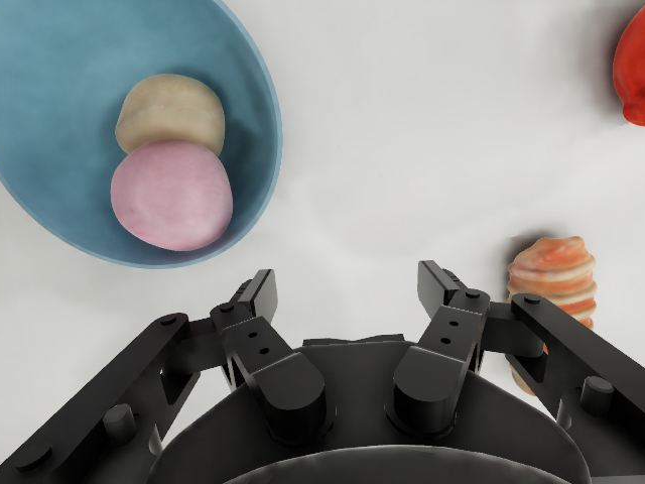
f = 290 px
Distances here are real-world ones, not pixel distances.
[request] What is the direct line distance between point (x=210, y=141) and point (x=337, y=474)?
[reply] 19.4 centimeters
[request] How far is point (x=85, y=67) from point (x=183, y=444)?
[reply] 22.3 centimeters
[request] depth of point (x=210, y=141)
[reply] 18.6 centimeters
